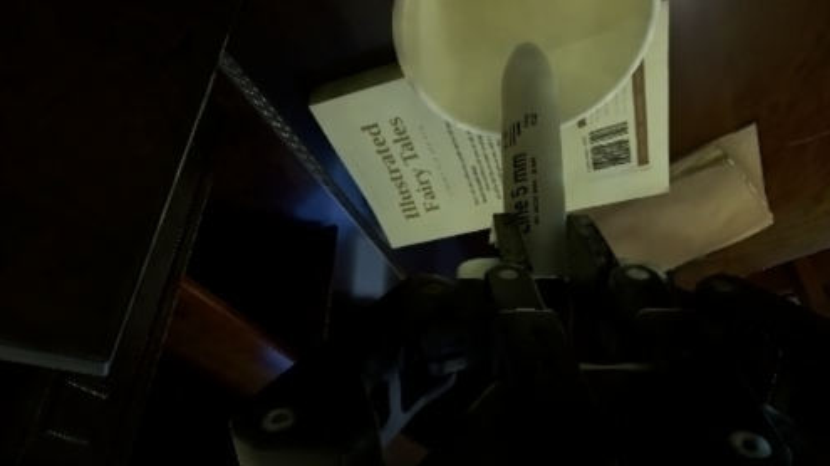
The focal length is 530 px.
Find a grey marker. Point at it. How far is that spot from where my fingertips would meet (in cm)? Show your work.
Where the fingertips would meet: pixel (537, 244), depth ≈ 17.2 cm
Grey marker: pixel (542, 170), depth ≈ 16.7 cm
Ahead = object depth - fingertip depth = 16.7 - 17.2 = -0.5 cm
Right of the fingertips ≈ 0.1 cm
Down from the fingertips ≈ -2.3 cm
Straight-line distance = √(ahead² + right² + down²) = √((-0.5)² + 0.1² + (-2.3)²) = 2.4 cm
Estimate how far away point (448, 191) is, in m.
0.362
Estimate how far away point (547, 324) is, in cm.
10.1
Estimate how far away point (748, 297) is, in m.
0.119
